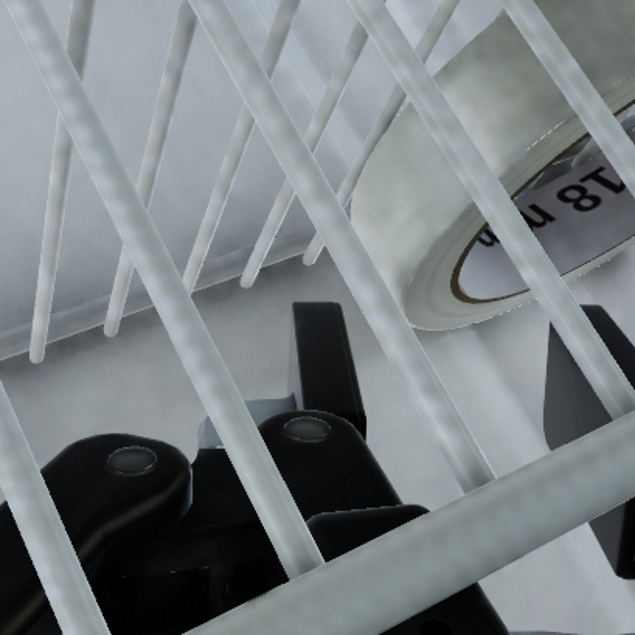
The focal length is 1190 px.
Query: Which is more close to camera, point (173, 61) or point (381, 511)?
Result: point (381, 511)
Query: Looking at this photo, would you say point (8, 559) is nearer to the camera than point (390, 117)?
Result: Yes
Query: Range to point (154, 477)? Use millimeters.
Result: 116
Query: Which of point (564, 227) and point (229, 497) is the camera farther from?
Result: point (564, 227)
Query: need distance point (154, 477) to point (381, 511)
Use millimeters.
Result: 24
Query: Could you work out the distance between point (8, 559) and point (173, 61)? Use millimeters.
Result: 57
